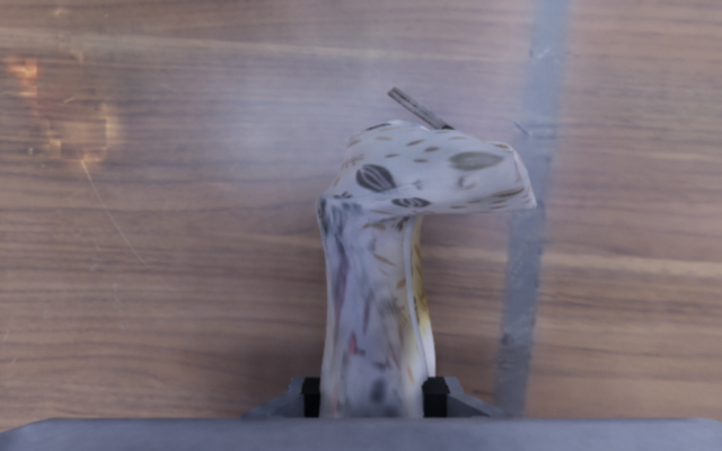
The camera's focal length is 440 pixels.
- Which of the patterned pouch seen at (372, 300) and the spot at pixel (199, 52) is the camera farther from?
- the spot at pixel (199, 52)
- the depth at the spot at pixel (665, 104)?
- 24.3 cm
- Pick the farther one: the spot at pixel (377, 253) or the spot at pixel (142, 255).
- the spot at pixel (142, 255)
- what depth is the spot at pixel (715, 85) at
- 24.2 cm
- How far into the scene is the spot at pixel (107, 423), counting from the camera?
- 11.5 cm
